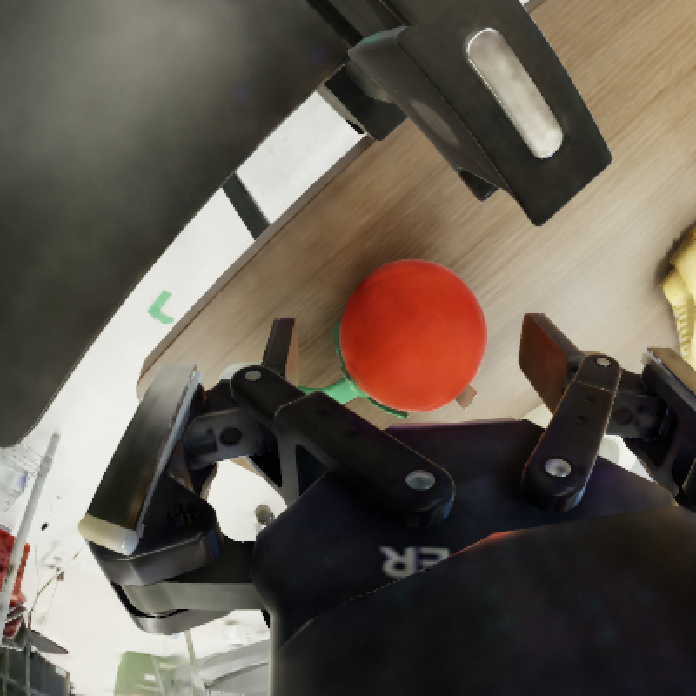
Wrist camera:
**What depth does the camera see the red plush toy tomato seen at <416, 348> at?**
Roughly 144mm from the viewpoint.

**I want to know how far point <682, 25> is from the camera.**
Depth: 133mm.

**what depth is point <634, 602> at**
Roughly 31mm from the viewpoint.

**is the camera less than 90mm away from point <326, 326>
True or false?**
False.

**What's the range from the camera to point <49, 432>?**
1081mm or so.

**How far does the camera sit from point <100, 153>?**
I'd say 80mm.

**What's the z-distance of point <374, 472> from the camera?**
78mm from the camera.

